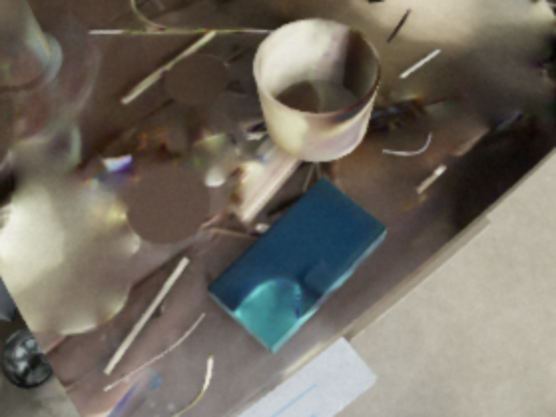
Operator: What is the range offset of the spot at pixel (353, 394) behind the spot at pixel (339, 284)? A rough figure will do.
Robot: The gap is 0.50 metres.
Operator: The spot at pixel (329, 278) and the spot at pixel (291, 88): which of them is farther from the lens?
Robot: Looks like the spot at pixel (291, 88).
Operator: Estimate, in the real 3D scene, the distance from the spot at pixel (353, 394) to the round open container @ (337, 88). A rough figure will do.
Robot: Best guess: 0.59 metres.
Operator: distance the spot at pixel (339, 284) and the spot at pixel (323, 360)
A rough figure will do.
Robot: About 0.56 metres.
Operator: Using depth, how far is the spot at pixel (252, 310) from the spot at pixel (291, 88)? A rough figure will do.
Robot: ~0.23 metres
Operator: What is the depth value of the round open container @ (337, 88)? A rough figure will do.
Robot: About 0.61 metres.
